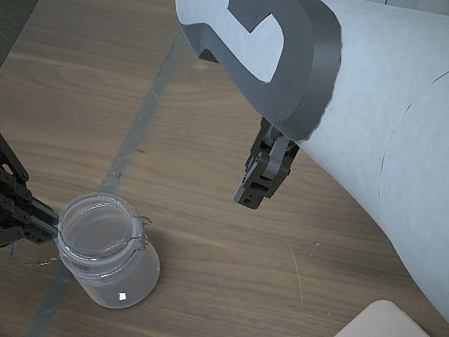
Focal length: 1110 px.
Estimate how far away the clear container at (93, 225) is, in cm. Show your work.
Physical span ≈ 9.1 cm
Opposite edges: (76, 278), (119, 196)
Span in the image = √((119 − 76)² + (278 − 196)²) = 93 px
Depth = focal length × physical span / span in the image = 1110 × 9.1 / 93 = 108.6 cm
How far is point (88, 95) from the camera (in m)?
1.255
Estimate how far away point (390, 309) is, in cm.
94.5
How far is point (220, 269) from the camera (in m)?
1.080
